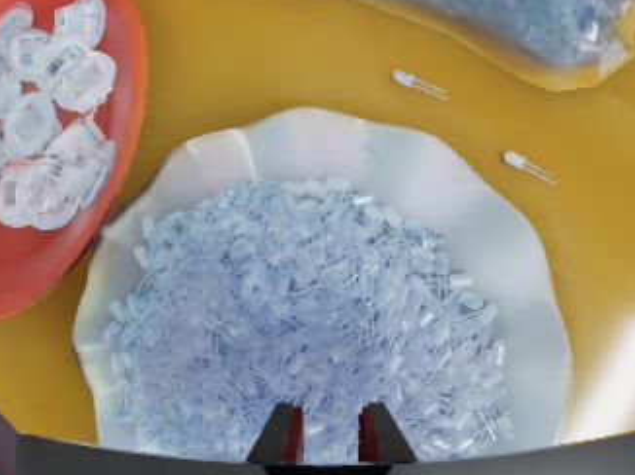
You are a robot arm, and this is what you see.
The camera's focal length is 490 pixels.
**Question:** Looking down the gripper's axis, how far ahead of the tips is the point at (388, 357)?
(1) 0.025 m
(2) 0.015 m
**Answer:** 1

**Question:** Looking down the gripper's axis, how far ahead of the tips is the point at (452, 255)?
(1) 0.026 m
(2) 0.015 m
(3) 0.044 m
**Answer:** 3

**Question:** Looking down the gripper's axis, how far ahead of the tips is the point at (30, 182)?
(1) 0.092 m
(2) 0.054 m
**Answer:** 2

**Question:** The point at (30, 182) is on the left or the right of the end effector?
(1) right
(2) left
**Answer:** 2

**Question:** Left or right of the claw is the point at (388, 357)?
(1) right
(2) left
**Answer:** 1

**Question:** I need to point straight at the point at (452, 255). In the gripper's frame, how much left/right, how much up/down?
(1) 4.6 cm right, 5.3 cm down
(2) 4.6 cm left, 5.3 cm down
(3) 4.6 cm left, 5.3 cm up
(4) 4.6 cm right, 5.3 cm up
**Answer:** 4

